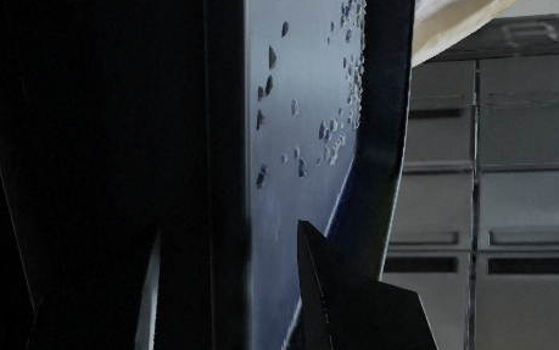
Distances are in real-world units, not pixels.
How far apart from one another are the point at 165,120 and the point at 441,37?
72.3cm

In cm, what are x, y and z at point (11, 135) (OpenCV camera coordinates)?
(-4.2, -0.6, 14.8)

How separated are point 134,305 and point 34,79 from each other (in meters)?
0.108

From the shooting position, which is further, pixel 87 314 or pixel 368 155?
pixel 368 155

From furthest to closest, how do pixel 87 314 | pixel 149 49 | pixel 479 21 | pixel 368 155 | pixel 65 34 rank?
pixel 479 21
pixel 368 155
pixel 65 34
pixel 149 49
pixel 87 314

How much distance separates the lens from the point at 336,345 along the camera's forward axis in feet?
0.362

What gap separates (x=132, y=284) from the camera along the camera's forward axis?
0.122m

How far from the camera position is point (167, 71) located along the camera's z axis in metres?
0.148

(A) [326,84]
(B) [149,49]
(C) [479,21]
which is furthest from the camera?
(C) [479,21]

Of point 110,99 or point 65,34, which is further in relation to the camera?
point 65,34

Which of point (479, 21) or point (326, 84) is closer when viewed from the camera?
point (326, 84)

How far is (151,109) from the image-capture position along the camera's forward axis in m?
0.152

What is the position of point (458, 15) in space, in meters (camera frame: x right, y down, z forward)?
(0.156, -0.139, 0.850)

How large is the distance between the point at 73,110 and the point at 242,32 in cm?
10.5

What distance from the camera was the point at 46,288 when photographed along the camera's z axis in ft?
0.522

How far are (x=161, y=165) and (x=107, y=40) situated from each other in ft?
0.071

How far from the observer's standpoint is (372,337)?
4.41 inches

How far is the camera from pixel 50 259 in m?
0.158

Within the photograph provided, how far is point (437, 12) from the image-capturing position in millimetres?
843

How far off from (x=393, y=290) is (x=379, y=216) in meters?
0.366

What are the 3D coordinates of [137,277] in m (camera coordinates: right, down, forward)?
(-0.018, 0.013, 0.125)

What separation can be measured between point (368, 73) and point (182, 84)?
0.400 meters

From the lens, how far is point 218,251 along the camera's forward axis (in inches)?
5.92
